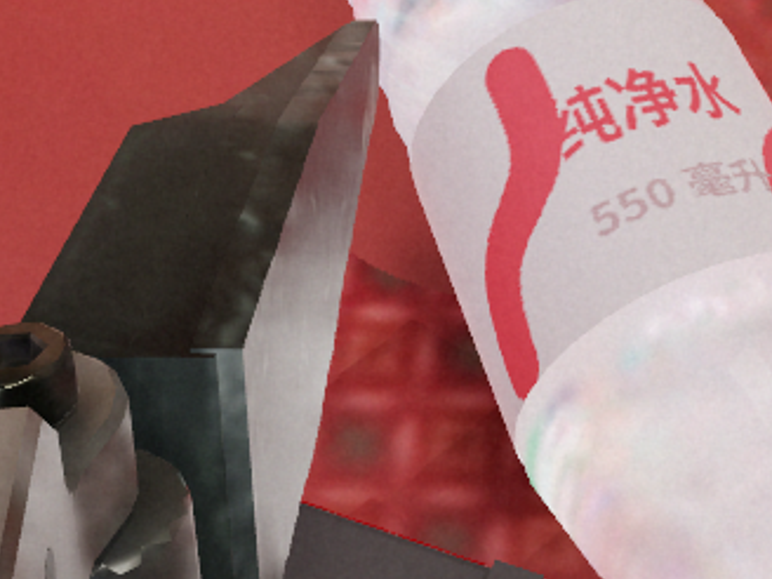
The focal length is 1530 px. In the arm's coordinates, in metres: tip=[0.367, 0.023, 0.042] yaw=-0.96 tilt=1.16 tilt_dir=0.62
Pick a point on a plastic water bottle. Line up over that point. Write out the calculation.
Plastic water bottle: at (770, 516)
Spot straight below the gripper: (621, 565)
Gap right in the image ≈ 0.019 m
Gap up in the image ≈ 0.000 m
Image right, in the arm's axes = (cos(yaw), sin(yaw)) = (cos(-0.96), sin(-0.96)) = (0.574, -0.819)
Image up, in the arm's axes = (-sin(yaw), cos(yaw)) = (0.819, 0.574)
Move = gap right × image right + gap up × image up = 0.019 × (0.574, -0.819) + 0.000 × (0.819, 0.574) = (0.011, -0.016) m
Target = tip + move = (0.367, 0.023) + (0.011, -0.016) = (0.378, 0.007) m
Distance to move = √(0.011² + (-0.016)²) = 0.019 m
Lined up before moving (within 0.02 m)? 0.019 < 0.02, so yes
